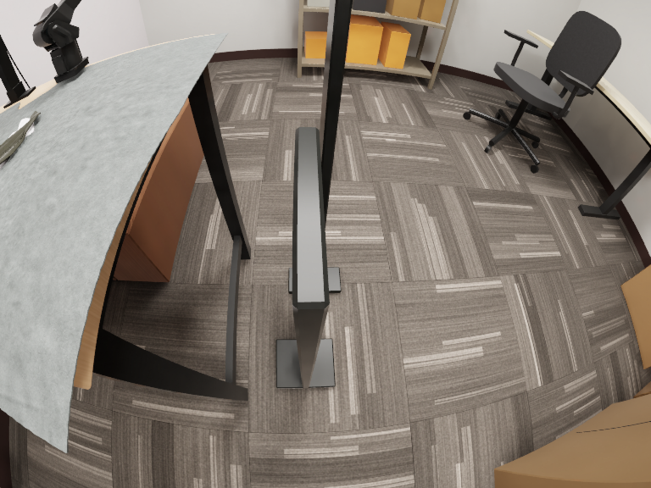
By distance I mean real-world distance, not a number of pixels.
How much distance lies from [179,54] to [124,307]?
36.05 inches

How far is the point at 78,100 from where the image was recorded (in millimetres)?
293

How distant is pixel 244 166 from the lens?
1.284 m

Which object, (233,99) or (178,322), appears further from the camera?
(233,99)

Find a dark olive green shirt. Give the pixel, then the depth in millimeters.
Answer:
(19,134), 240 millimeters

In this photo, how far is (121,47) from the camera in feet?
4.420

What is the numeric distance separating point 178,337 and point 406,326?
78.1 centimetres

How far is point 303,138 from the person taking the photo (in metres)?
0.218

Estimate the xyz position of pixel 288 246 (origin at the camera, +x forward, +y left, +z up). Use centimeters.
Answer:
(107.0, 13.8, -0.8)

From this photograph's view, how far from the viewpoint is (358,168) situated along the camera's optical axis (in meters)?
1.323

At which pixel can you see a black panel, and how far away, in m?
(304,364), 0.332 m

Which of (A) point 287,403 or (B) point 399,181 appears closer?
(A) point 287,403

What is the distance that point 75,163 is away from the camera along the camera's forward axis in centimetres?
21.5

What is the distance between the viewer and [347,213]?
1.173 meters

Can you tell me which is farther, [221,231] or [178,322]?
[221,231]

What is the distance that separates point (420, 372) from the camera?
0.847 metres

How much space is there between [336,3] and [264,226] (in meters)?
0.919

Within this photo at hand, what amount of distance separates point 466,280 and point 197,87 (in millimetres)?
1092

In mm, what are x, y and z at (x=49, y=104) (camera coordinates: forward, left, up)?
(300, 497, 251)
